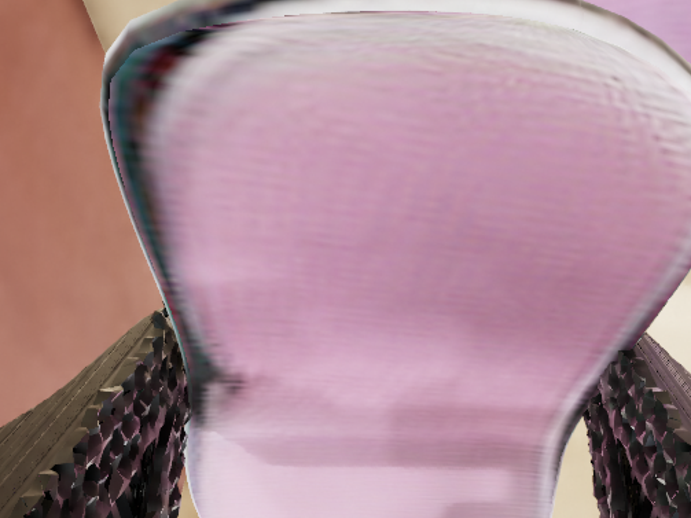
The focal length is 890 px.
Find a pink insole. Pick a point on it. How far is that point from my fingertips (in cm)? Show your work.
Where the fingertips would meet: pixel (388, 329), depth: about 14.7 cm
Pink insole: pixel (341, 352), depth: about 12.6 cm
Ahead = object depth - fingertip depth = 12.6 - 14.7 = -2.1 cm
Right of the fingertips: about -0.6 cm
Down from the fingertips: about 0.2 cm
Straight-line distance = sqrt(ahead^2 + right^2 + down^2) = sqrt((-2.1)^2 + (-0.6)^2 + 0.2^2) = 2.2 cm
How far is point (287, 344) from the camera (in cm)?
12.3
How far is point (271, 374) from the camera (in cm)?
13.3
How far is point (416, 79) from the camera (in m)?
0.074
